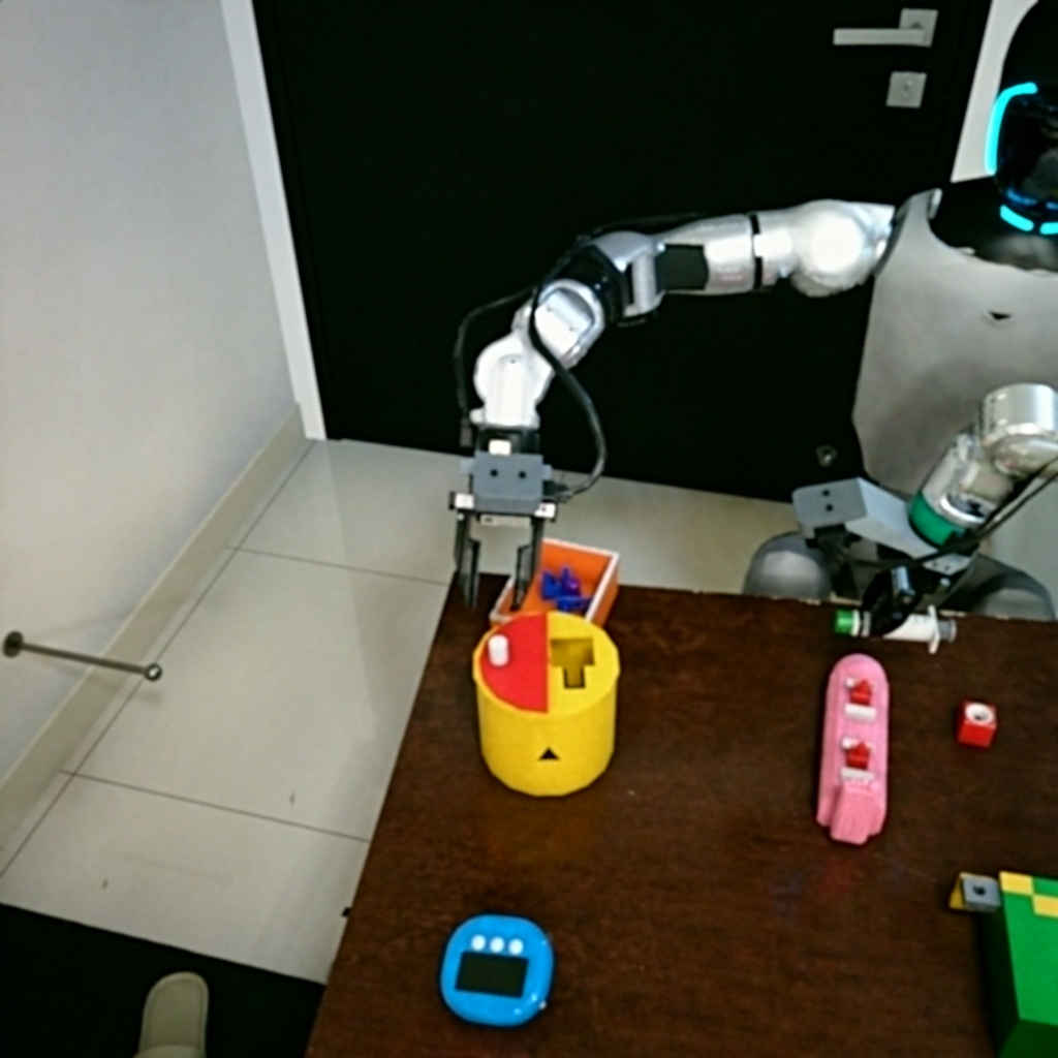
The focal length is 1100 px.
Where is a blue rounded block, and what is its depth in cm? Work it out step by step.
Position in the image: (506, 988)
Opposite edges: (444, 963), (550, 977)
Size in the image = √((550 - 444)² + (977 - 963)²) = 107 px
Real size ≈ 7.6 cm
Distance = focal length · real size / size in the image = 1100 · 7.6 / 107 = 78.1 cm
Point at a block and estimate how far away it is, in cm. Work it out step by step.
Position in the image: (969, 730)
Opposite edges: (972, 743), (980, 704)
Size in the image = √((980 - 972)² + (743 - 704)²) = 40 px
Real size ≈ 3.4 cm
Distance = focal length · real size / size in the image = 1100 · 3.4 / 40 = 93.5 cm
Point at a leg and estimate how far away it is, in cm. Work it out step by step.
Position in the image: (843, 786)
Opposite edges: (822, 746), (886, 751)
Size in the image = √((886 - 822)² + (751 - 746)²) = 64 px
Real size ≈ 5.1 cm
Distance = focal length · real size / size in the image = 1100 · 5.1 / 64 = 87.7 cm
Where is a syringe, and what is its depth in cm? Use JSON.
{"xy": [929, 633], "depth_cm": 91.6}
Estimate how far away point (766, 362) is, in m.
2.175
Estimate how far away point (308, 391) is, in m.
2.525
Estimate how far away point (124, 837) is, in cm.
175.9
